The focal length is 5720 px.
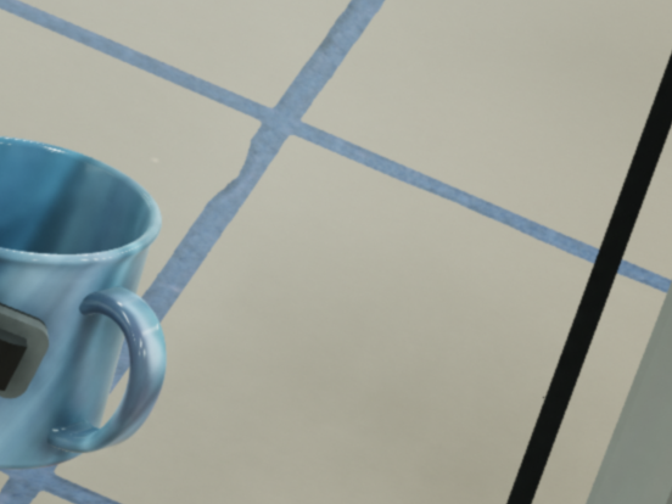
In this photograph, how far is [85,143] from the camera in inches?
72.42

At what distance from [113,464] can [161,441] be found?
2.2cm

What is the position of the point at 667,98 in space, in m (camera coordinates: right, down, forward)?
(0.043, -0.020, 0.738)

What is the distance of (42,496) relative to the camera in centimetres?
167.5

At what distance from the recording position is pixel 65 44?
1.89m

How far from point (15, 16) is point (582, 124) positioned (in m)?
0.20

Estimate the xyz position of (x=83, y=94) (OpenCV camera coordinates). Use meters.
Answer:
(-0.082, -0.051, 1.863)

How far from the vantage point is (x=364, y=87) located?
1917 mm

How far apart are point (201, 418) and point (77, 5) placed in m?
0.23

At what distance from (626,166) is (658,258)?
5.3 centimetres

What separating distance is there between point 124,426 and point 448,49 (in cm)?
46.8

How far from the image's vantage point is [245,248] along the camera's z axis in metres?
1.81

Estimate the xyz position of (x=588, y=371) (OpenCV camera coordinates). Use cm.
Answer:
(8.0, 3.8, 181.3)

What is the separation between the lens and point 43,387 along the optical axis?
59.66 inches

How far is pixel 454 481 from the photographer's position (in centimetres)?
174.2

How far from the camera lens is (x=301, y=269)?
5.953 ft

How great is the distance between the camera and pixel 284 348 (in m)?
1.77
